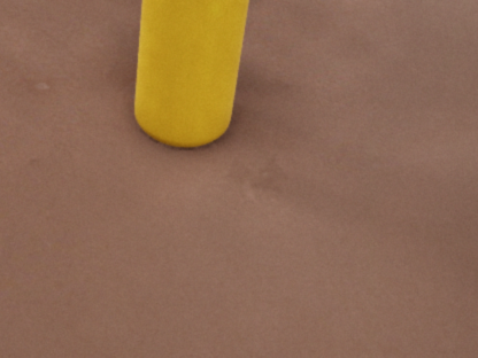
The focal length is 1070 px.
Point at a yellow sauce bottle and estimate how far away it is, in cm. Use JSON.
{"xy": [210, 31], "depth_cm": 56.9}
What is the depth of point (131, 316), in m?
0.534
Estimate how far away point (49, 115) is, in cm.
63.8
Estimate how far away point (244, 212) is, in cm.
59.3
